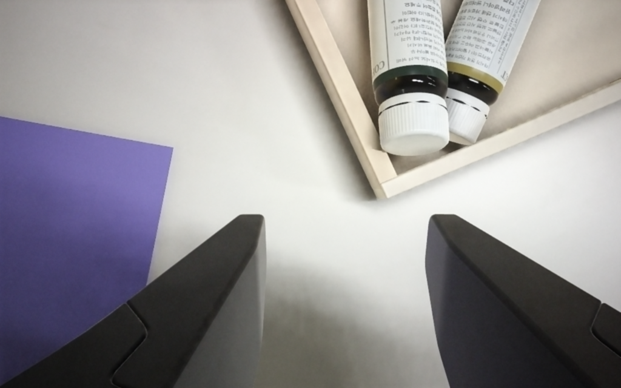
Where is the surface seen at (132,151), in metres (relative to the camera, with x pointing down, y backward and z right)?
(-0.016, -0.231, -0.067)

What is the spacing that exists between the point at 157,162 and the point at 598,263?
164mm

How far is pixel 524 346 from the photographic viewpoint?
0.211 ft

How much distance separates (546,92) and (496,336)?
17.1 centimetres

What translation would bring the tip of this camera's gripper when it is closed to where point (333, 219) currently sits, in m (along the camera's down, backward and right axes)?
(0.001, -0.123, 0.002)

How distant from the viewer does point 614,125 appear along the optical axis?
221 millimetres

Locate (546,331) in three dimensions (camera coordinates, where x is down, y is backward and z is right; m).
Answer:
(0.014, -0.062, 0.024)

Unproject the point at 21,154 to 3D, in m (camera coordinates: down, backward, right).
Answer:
(-0.015, -0.234, -0.109)

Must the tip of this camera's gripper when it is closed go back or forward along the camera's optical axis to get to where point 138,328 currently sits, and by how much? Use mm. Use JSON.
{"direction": "back", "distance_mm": 41}

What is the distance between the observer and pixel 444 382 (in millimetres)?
221

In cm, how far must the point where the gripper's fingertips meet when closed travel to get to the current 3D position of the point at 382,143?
9.2

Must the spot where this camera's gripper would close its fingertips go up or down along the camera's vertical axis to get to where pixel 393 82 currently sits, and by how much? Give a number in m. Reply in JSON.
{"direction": "up", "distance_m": 0.042}

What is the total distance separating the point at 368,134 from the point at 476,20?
2.02 inches

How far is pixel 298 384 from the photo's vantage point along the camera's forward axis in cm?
22.5

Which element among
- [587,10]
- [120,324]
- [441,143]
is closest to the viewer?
[120,324]

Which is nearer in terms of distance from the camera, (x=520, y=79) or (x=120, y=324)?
(x=120, y=324)

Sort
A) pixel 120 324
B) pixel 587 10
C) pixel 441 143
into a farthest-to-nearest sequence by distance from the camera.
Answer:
1. pixel 587 10
2. pixel 441 143
3. pixel 120 324

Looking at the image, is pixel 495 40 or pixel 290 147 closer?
pixel 495 40

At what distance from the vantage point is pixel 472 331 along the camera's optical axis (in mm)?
79

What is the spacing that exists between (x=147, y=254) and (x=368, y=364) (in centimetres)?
9.0

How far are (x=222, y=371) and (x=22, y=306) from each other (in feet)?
0.623

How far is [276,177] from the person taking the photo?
0.228 meters

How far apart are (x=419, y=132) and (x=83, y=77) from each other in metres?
0.132

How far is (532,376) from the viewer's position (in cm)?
6.3

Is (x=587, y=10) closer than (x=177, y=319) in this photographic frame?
No

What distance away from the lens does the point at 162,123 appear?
0.761ft

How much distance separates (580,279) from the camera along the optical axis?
0.720 feet
